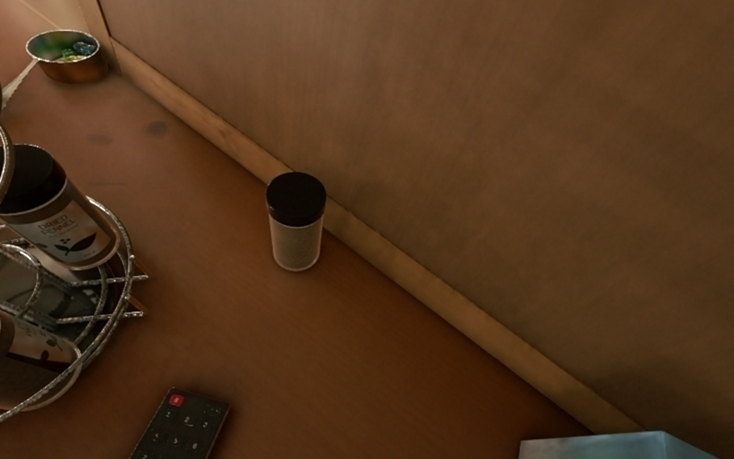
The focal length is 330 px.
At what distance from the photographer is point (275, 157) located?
323 millimetres

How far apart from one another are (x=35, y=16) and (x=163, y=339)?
482 mm

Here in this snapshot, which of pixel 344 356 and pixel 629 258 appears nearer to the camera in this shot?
pixel 629 258

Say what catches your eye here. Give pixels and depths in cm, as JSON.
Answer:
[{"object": "small round metal container", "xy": [96, 68], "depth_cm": 39.2}, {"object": "black remote control", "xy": [186, 418], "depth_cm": 22.1}, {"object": "jar", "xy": [49, 208], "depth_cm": 21.2}]

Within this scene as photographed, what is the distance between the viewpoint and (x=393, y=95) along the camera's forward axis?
21.0cm

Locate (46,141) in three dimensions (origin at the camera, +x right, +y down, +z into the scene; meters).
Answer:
(-0.318, -0.088, 0.343)

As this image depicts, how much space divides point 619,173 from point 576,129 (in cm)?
3.1

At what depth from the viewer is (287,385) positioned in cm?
25.9

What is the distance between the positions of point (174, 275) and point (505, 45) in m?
0.298

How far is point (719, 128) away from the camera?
12.8 centimetres

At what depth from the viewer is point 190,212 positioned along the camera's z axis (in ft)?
1.071

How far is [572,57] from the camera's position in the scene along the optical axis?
0.473 feet

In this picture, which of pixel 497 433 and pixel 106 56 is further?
pixel 106 56

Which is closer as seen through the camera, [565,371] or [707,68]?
[707,68]

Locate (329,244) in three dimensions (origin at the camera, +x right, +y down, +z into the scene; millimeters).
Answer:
(-38, 15, 333)

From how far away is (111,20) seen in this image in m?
0.360

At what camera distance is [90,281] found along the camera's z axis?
0.862 feet

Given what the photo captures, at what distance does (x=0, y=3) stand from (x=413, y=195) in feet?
1.973
